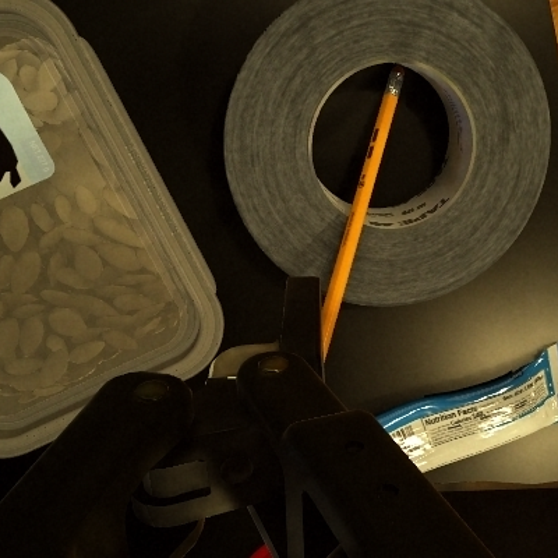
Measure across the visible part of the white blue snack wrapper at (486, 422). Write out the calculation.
Physical size ≈ 4.0 cm
Endpoints: (472, 386), (496, 447)
Apparent size = √((496 − 472)² + (447 − 386)²) = 66 px
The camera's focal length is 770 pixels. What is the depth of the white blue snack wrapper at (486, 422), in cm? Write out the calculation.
Distance from the camera = focal length × physical size ÷ apparent size = 770 × 4.0 ÷ 66 = 46.7 cm
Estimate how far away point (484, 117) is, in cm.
36.0
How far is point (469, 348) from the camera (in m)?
0.45
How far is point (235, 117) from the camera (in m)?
0.35
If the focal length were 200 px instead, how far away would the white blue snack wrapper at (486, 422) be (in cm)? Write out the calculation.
Distance from the camera = focal length × physical size ÷ apparent size = 200 × 4.0 ÷ 66 = 12.1 cm
